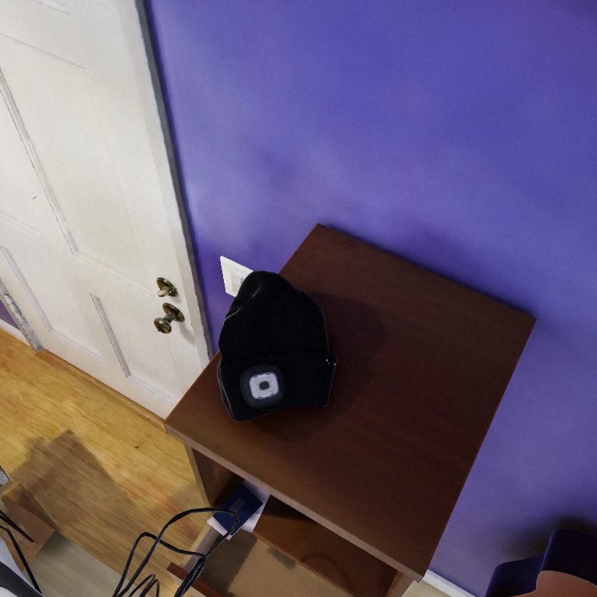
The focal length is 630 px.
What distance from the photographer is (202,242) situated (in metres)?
1.298

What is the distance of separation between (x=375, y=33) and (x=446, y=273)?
1.271ft

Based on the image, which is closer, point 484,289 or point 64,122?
point 484,289

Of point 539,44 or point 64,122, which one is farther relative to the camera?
point 64,122

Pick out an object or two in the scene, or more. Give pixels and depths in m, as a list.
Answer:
- black cap (252, 369): 0.790 m
- light switch (228, 267): 1.290 m

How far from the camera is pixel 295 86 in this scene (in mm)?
862

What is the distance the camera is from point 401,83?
77.0 cm

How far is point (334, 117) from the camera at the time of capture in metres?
0.866

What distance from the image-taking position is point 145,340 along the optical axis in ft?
6.316

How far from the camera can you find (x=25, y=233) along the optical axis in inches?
70.01

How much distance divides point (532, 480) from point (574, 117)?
85.3 centimetres

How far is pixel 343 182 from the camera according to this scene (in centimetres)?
94.9

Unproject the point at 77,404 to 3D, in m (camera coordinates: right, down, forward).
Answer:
(-0.870, 0.417, 2.458)

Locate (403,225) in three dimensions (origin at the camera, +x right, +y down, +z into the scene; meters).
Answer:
(0.159, -0.111, 0.948)

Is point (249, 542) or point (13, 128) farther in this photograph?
point (13, 128)

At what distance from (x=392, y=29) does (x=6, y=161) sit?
1155 millimetres

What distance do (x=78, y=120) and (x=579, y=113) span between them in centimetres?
93.3

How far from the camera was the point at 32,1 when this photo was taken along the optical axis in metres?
1.024
